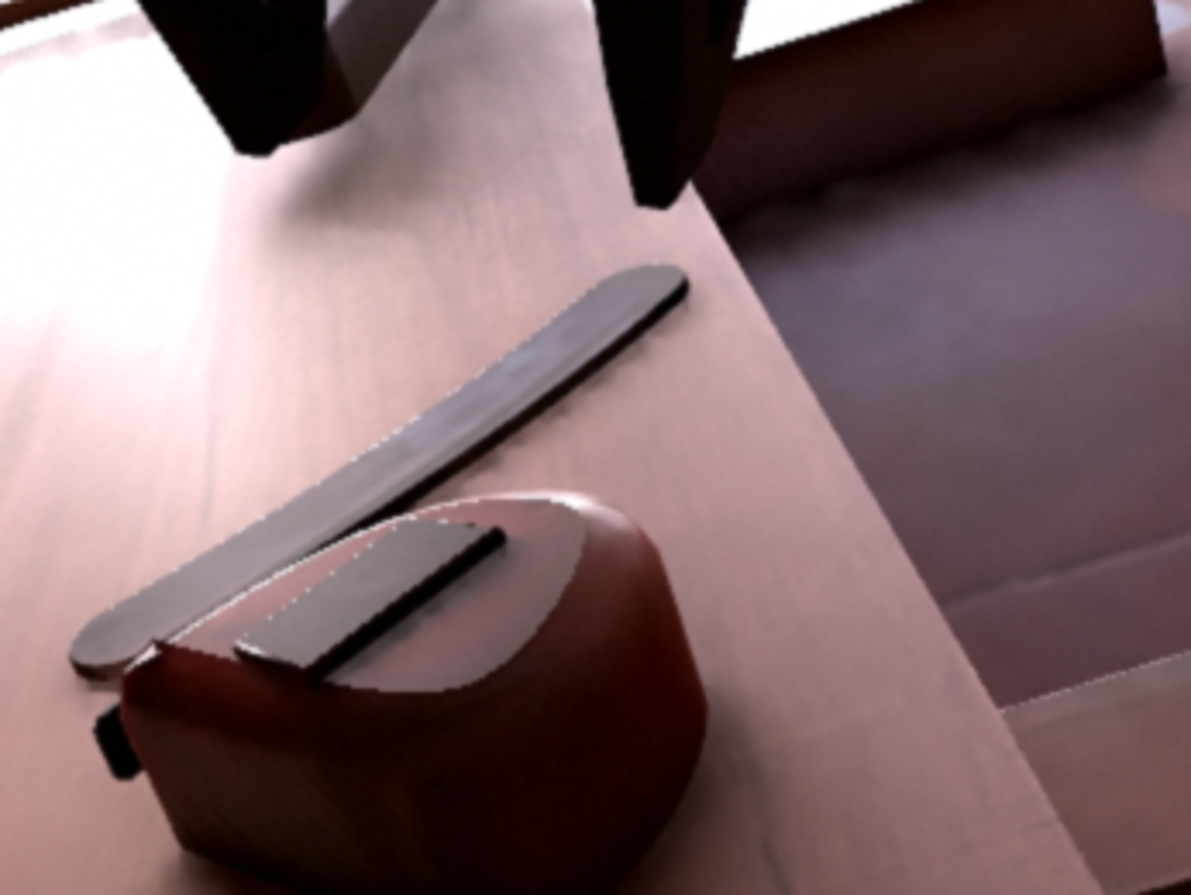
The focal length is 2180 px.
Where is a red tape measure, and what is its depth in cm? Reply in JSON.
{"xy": [425, 765], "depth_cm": 25.1}
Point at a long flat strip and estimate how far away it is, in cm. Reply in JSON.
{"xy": [442, 432], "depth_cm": 38.2}
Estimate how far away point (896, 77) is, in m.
0.722
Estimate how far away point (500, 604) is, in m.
0.268
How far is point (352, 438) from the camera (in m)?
0.398
